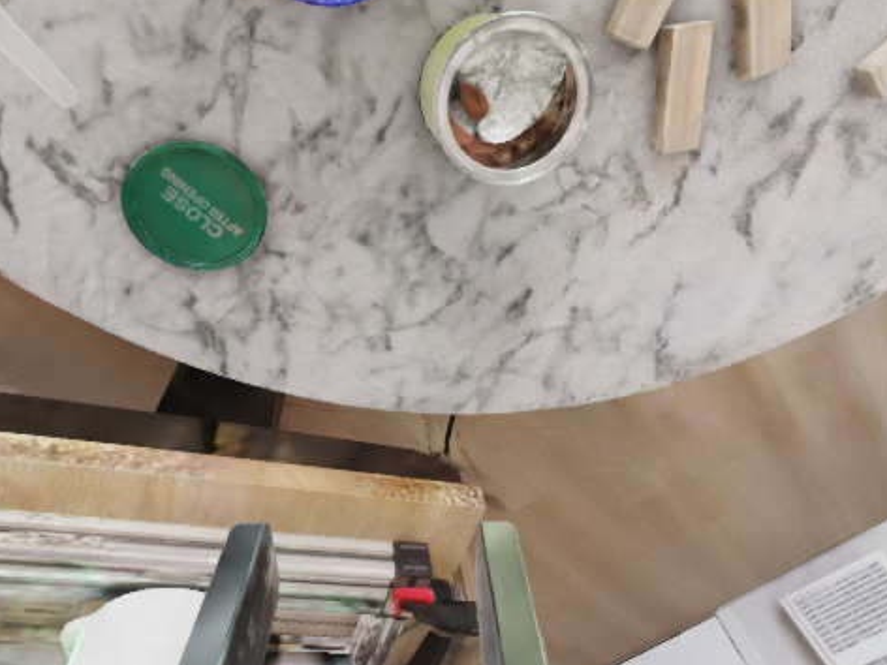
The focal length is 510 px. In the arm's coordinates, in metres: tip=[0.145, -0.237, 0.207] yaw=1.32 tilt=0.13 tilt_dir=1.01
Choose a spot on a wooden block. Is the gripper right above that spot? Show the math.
Wooden block: pixel (673, 61)
Going straight down, the gripper lands at: (355, 180)
Error right in the picture ≈ 0.196 m
Error up in the picture ≈ 0.071 m
Picture right, in the arm's axes = (cos(yaw), sin(yaw)) = (cos(1.32), sin(1.32)) = (0.248, 0.969)
Picture up, in the arm's axes = (-sin(yaw), cos(yaw)) = (-0.969, 0.248)
Move = error right · picture right + error up · picture up = 0.196 · (0.248, 0.969) + 0.071 · (-0.969, 0.248) = (-0.020, 0.208) m
Target = tip + move = (0.145, -0.237) + (-0.020, 0.208) = (0.125, -0.029) m
Length of the move = √((-0.020)² + 0.208²) = 0.209 m
Lined up (within 0.02 m)? 0.209 ≥ 0.02, so no
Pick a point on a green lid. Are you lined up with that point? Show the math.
Green lid: pixel (207, 194)
Going straight down, the gripper lands at: (355, 180)
Error right in the picture ≈ -0.093 m
Error up in the picture ≈ -0.004 m
Picture right, in the arm's axes = (cos(yaw), sin(yaw)) = (cos(1.32), sin(1.32)) = (0.248, 0.969)
Picture up, in the arm's axes = (-sin(yaw), cos(yaw)) = (-0.969, 0.248)
Move = error right · picture right + error up · picture up = -0.093 · (0.248, 0.969) + (-0.004) · (-0.969, 0.248) = (-0.019, -0.091) m
Target = tip + move = (0.145, -0.237) + (-0.019, -0.091) = (0.126, -0.328) m
Length of the move = √((-0.019)² + (-0.091)²) = 0.093 m
Lined up (within 0.02 m)? 0.093 ≥ 0.02, so no
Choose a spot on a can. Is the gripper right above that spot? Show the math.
Can: pixel (483, 51)
Going straight down, the gripper lands at: (355, 180)
Error right in the picture ≈ 0.070 m
Error up in the picture ≈ 0.079 m
Picture right, in the arm's axes = (cos(yaw), sin(yaw)) = (cos(1.32), sin(1.32)) = (0.248, 0.969)
Picture up, in the arm's axes = (-sin(yaw), cos(yaw)) = (-0.969, 0.248)
Move = error right · picture right + error up · picture up = 0.070 · (0.248, 0.969) + 0.079 · (-0.969, 0.248) = (-0.059, 0.087) m
Target = tip + move = (0.145, -0.237) + (-0.059, 0.087) = (0.086, -0.150) m
Length of the move = √((-0.059)² + 0.087²) = 0.105 m
Lined up (within 0.02 m)? 0.105 ≥ 0.02, so no
